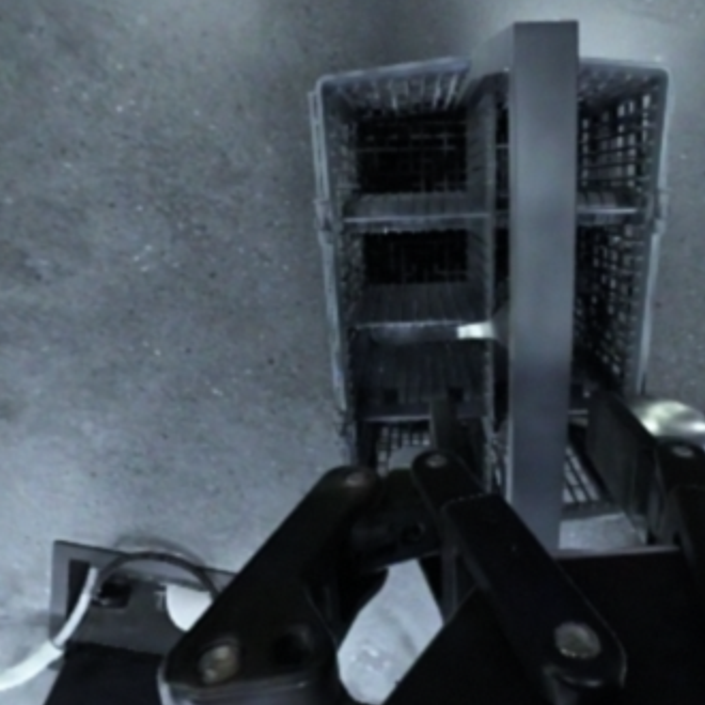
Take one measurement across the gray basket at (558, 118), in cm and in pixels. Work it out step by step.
Real size ≈ 15.0 cm
Edge pixels: (327, 293), (655, 280)
Apparent size = √((655 − 327)² + (293 − 280)²) = 328 px
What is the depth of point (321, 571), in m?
0.095
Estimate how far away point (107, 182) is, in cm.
34.1
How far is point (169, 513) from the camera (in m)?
0.417
